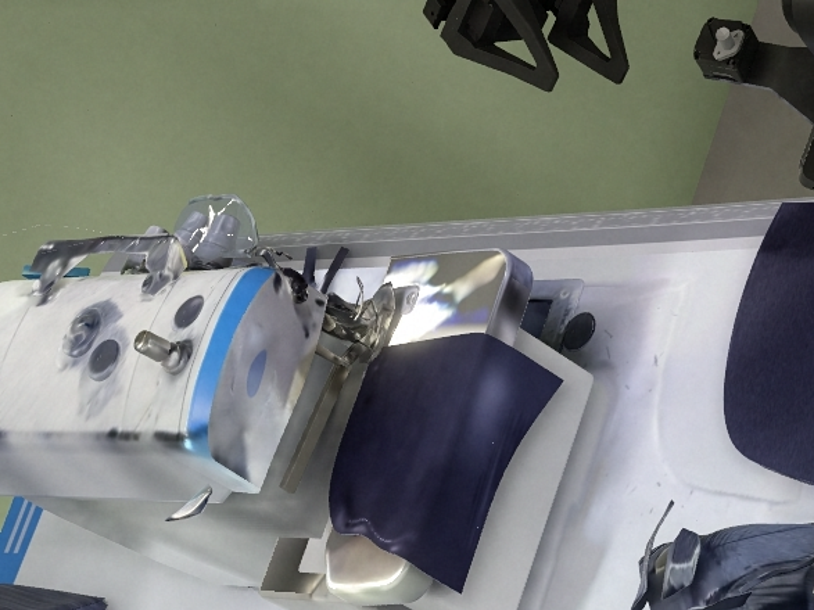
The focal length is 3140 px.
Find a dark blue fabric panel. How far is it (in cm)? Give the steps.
Position in the image: (449, 470)
Edge pixels: (381, 548), (485, 333)
Apparent span = √((485 − 381)² + (548 − 333)²) = 239 px
Actual span ≈ 13.8 cm
Distance from the camera = focal length × actual span ÷ apparent span = 3140 × 13.8 ÷ 239 = 181.3 cm
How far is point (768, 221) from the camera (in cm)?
184.7
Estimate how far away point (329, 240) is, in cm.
215.8
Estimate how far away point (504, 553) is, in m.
1.822
